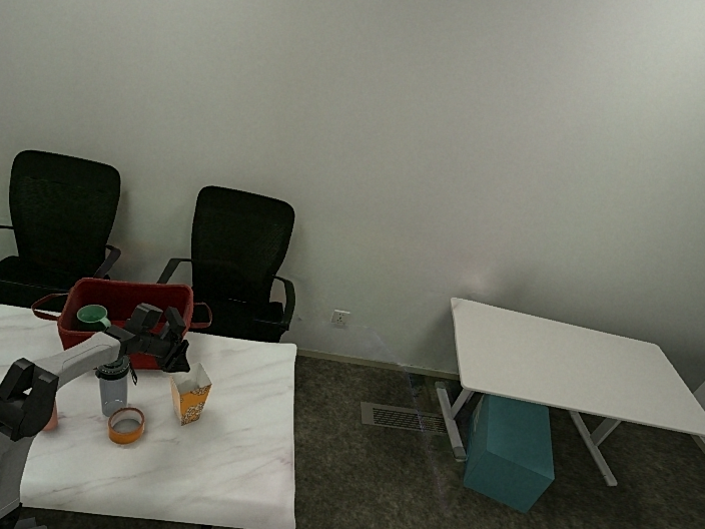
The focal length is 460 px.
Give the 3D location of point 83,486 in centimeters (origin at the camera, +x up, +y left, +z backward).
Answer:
(-56.4, 68.3, -118.9)

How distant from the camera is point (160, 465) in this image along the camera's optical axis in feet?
4.207

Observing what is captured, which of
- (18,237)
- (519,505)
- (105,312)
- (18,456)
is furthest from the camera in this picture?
(519,505)

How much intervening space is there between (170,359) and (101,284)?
52.1 cm

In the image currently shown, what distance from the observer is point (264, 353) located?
5.653 feet

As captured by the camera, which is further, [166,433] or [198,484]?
[166,433]

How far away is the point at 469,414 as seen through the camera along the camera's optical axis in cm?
273.1

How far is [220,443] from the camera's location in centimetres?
138.1

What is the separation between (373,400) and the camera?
2.630 meters

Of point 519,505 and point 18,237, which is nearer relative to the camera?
point 18,237

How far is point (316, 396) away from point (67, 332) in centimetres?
144.8

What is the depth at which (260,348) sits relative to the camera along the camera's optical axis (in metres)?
1.739

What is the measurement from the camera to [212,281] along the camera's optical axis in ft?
7.341

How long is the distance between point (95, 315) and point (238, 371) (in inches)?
20.05

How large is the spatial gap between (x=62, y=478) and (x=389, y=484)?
1.468m

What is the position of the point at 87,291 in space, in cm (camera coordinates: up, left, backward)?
(-9.1, 90.0, -158.7)

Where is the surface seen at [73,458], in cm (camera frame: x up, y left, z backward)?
(-51.4, 73.8, -123.9)

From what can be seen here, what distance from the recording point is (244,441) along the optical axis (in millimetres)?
1407

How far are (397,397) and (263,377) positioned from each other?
126.8 cm

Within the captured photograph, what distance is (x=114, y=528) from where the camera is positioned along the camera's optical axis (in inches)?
70.01

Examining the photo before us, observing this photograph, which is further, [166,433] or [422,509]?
[422,509]

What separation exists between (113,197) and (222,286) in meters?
0.618

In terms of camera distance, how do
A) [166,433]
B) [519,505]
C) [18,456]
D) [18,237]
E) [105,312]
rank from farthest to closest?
1. [519,505]
2. [18,237]
3. [105,312]
4. [166,433]
5. [18,456]
